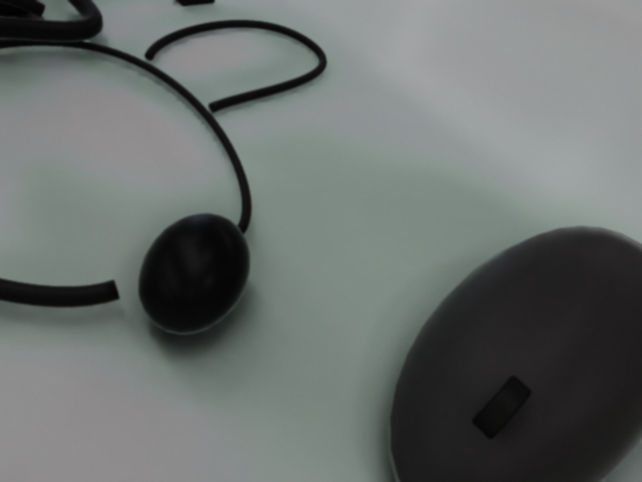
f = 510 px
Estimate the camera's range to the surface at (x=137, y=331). 14.6 centimetres
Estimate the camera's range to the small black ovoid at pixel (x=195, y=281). 13.4 centimetres
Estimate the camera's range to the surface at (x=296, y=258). 17.8 centimetres
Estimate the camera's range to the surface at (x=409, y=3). 37.4 centimetres
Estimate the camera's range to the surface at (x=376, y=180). 21.8 centimetres
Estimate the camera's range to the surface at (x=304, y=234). 18.7 centimetres
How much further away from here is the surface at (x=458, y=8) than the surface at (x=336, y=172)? 16.9 centimetres
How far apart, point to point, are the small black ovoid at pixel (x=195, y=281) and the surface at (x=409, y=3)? 31.8 centimetres
